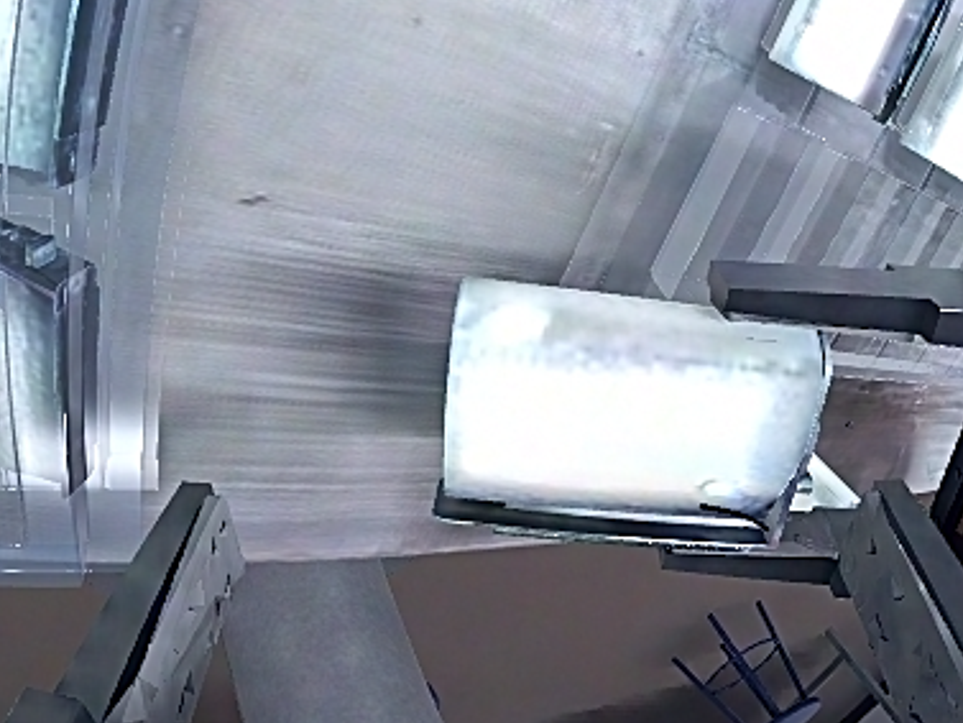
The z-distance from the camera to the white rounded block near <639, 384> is 0.129 metres.
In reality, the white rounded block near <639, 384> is 0.068 metres wide.
